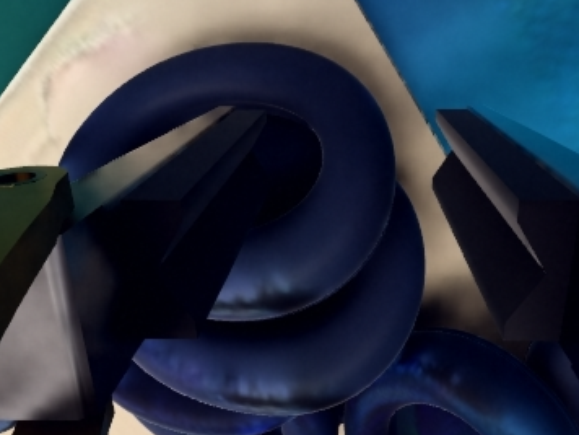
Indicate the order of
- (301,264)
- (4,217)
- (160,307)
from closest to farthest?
(4,217) → (160,307) → (301,264)

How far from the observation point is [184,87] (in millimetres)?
155

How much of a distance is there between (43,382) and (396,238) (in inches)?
3.93

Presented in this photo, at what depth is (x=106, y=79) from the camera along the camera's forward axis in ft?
0.655

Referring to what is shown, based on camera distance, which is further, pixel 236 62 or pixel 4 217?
pixel 236 62

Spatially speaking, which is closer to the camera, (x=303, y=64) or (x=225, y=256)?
(x=225, y=256)

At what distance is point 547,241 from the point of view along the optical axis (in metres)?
0.062

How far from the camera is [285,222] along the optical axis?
0.126 m

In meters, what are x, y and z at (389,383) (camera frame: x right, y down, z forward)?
(0.032, 0.053, 0.164)

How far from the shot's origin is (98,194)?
0.066 metres

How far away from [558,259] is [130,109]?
129mm

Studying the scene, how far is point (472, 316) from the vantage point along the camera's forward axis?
18.3 cm

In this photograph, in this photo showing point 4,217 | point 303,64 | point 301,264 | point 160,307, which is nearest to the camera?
point 4,217

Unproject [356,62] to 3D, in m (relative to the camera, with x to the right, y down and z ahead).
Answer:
(0.021, -0.048, 0.157)

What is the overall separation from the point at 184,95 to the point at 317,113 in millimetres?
44

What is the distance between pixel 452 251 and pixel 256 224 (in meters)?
0.071

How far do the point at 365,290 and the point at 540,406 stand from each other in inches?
2.24

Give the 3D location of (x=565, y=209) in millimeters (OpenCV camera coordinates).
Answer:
(33, -1, 60)

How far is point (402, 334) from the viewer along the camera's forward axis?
0.136 m

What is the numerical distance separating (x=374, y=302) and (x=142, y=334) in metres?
0.076

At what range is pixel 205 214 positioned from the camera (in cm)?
9.1

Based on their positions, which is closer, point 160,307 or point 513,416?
point 160,307

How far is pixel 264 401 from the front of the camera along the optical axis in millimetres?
136
